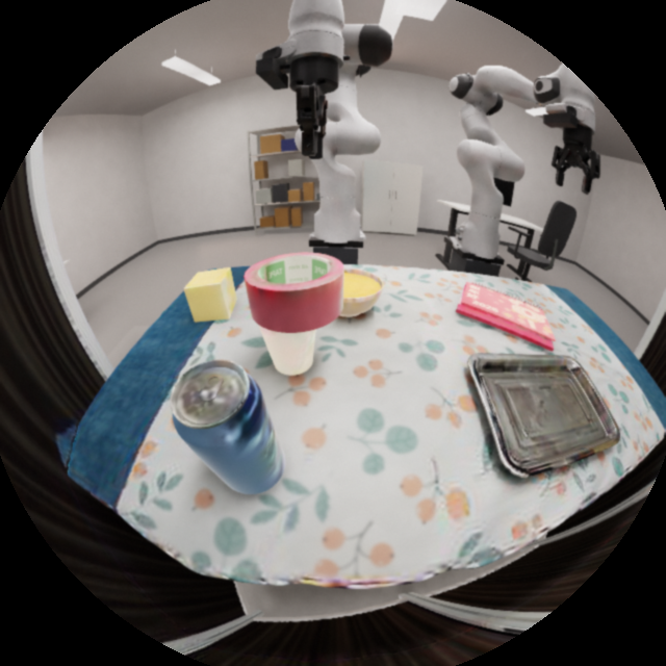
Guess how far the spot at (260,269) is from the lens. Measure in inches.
10.0 in.
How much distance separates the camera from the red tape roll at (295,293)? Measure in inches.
8.2 in.
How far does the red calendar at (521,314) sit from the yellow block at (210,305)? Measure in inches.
23.5 in.
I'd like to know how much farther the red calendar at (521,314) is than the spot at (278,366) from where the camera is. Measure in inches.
3.9 in.
